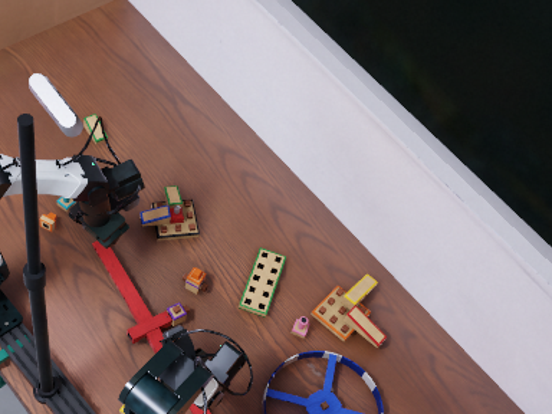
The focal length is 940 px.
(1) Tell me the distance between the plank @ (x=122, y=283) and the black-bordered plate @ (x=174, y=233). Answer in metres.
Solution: 0.18 metres
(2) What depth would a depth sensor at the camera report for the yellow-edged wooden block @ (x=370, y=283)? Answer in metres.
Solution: 2.11 metres
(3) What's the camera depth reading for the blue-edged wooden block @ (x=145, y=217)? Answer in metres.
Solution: 2.11 metres
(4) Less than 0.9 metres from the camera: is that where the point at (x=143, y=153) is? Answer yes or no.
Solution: No
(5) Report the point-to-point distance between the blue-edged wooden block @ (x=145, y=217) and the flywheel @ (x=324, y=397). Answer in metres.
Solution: 0.56 metres
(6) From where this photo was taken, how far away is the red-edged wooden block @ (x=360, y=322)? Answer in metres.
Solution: 2.04 metres
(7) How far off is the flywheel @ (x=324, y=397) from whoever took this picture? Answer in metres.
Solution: 1.95 metres
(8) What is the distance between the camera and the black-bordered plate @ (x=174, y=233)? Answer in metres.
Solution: 2.12 metres
